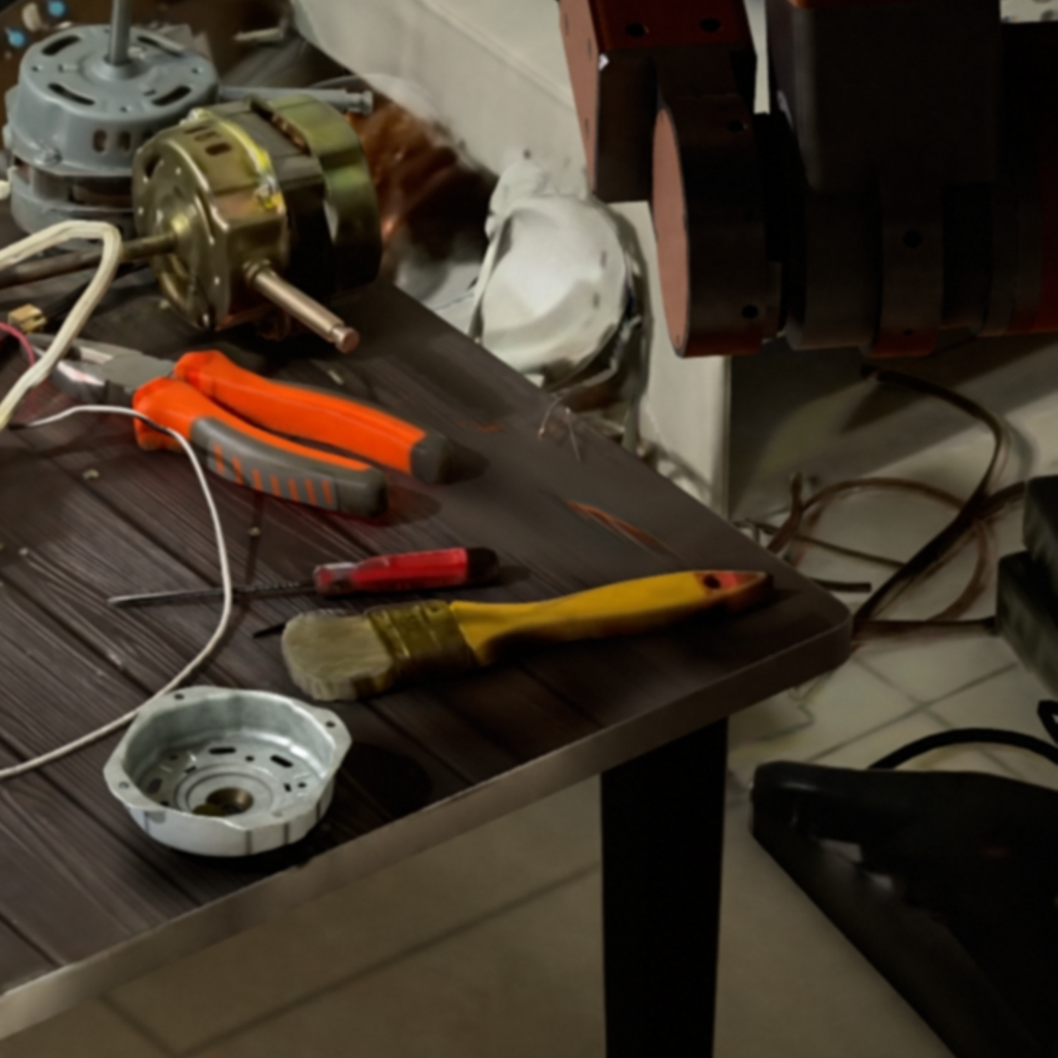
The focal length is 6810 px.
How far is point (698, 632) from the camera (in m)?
2.850
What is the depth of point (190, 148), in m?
2.995
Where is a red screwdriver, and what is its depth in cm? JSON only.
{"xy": [479, 564], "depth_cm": 287.6}
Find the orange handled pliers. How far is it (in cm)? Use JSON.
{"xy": [197, 390], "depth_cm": 297.9}
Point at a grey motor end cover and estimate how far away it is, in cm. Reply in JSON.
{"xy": [207, 722], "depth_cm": 277.8}
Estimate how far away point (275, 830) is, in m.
2.711
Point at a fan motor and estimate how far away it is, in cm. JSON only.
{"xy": [285, 244], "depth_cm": 298.8}
